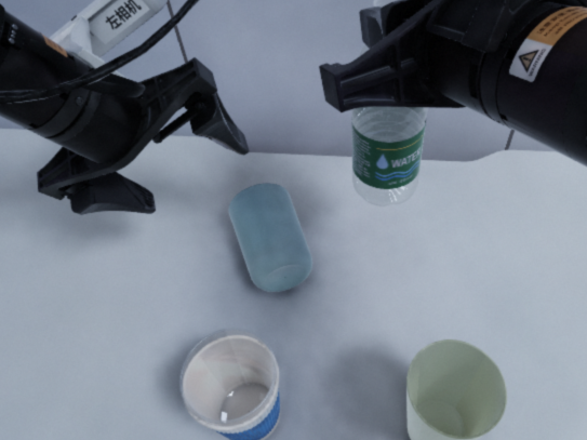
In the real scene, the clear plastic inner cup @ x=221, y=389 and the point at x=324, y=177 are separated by 296 millimetres, point to point.
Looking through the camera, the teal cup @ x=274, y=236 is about 509 millimetres away.
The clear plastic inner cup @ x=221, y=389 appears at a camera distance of 464 millimetres.
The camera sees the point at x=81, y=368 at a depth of 519 millimetres.
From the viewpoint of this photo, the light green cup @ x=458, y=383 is 416 millimetres away.
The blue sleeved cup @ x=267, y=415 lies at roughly 403 millimetres from the camera.
